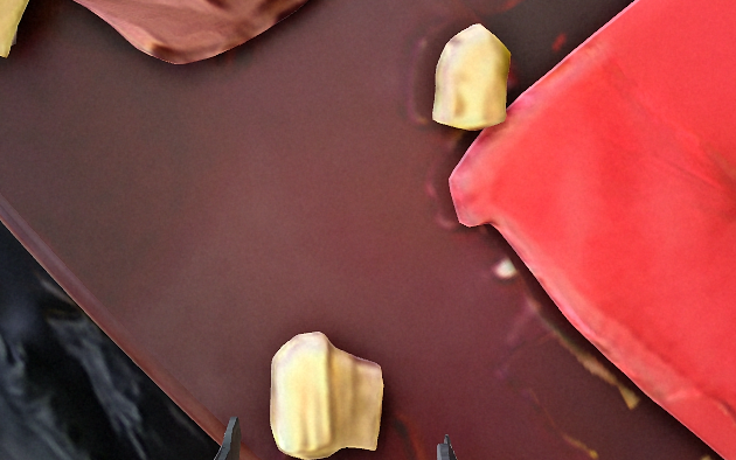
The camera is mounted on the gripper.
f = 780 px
Depth reading at the small pale yellow chunk seen at [462, 63] in inches? Digits only. Answer: 6.2
How far apart, point to point, are the spot at [722, 244] and the small pale yellow chunk seen at [462, 63] in inches? Digits only. Answer: 2.6
For this image, determine the depth of the spot at [344, 77]. Measure in inches. Digits only. Answer: 6.5
Compute the depth of the spot at [263, 74] in camera coordinates. Measure in inches. Digits only. Answer: 6.5
Depth to the spot at [691, 297], please. Measure in inches. Digits only. Answer: 6.3
What distance is the spot at [722, 244] from the camera at in inches? Digits only. Answer: 6.3
I want to know how far the spot at [206, 41] is from the camera. Measure in inches. Digits only. Answer: 6.3
